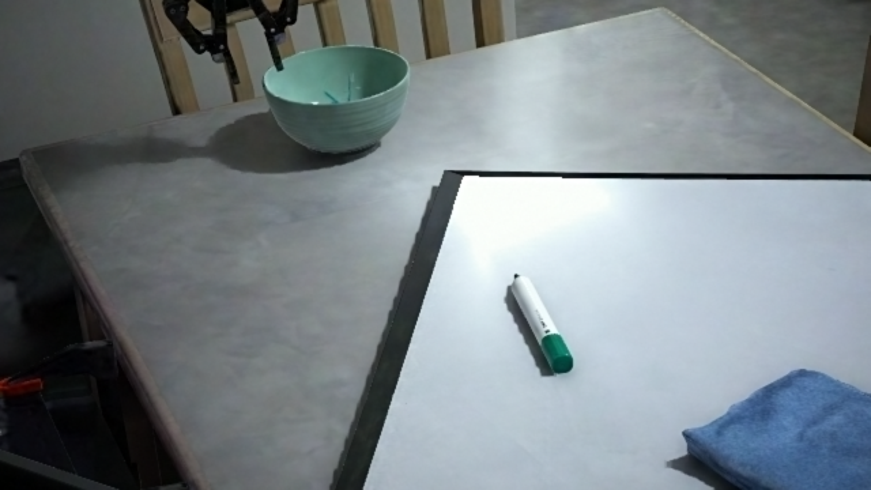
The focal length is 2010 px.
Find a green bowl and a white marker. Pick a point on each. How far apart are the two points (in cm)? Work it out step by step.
Green bowl: pixel (344, 93), depth: about 210.4 cm
White marker: pixel (531, 296), depth: about 169.5 cm
Gap in the image plane: about 26.7 cm
Depth gap = 210.4 - 169.5 = 40.9 cm
Distance = sqrt(gap in the image plane^2 + depth gap^2) = sqrt(26.7^2 + 40.9^2) = 48.8 cm
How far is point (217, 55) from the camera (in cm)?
197.7
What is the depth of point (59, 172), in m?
2.051
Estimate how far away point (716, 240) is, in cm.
179.6
